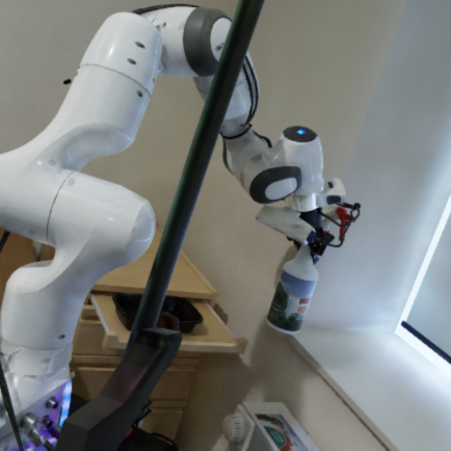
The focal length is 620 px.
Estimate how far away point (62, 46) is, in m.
1.929
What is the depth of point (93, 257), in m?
0.825
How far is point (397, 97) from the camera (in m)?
1.510
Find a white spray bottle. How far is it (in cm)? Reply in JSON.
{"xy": [293, 300], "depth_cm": 145.2}
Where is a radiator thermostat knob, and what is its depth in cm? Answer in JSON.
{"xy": [233, 433], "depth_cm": 145.4}
